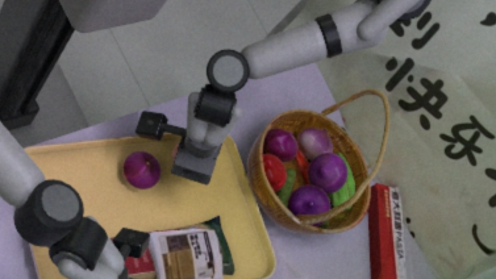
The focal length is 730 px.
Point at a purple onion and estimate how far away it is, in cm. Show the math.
Position in the image: (146, 175)
Endpoints: (122, 170), (161, 170)
Apparent span = 161 - 122 = 39 px
True span ~ 6.8 cm
Depth = focal length * true span / apparent span = 730 * 6.8 / 39 = 127.3 cm
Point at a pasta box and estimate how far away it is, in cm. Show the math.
Position in the image: (390, 261)
Endpoints: (369, 253), (405, 250)
Apparent span = sqrt((405 - 369)**2 + (253 - 250)**2) = 36 px
True span ~ 7.5 cm
Depth = focal length * true span / apparent span = 730 * 7.5 / 36 = 152.1 cm
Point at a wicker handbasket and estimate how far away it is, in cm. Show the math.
Position in the image: (294, 123)
Endpoints: (310, 110), (342, 231)
Apparent span = sqrt((342 - 310)**2 + (231 - 110)**2) = 125 px
True span ~ 25.5 cm
Depth = focal length * true span / apparent span = 730 * 25.5 / 125 = 148.9 cm
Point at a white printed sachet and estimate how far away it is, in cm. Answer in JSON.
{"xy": [187, 266], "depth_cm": 124.4}
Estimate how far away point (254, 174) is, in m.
1.370
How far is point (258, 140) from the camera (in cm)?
139.0
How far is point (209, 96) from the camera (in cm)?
110.0
